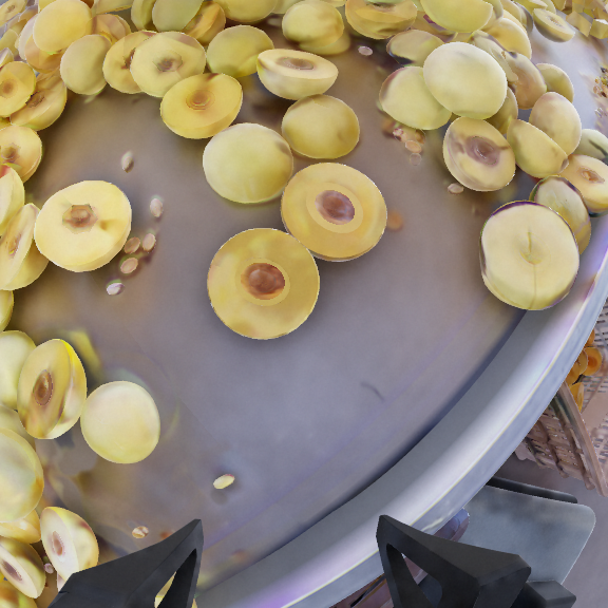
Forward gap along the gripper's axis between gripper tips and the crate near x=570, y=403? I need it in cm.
approx. 16.5 cm
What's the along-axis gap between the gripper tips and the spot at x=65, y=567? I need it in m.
approx. 0.025 m
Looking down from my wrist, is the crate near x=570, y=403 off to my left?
nope
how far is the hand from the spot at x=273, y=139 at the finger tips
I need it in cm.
approx. 22.7 cm
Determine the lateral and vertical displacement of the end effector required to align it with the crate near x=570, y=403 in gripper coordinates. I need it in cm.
right 38.7 cm, down 3.5 cm
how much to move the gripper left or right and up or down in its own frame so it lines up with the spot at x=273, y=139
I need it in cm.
left 0.7 cm, up 21.0 cm
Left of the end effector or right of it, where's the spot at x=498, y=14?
right
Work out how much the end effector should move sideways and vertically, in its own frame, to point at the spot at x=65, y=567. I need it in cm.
left 16.0 cm, down 9.2 cm
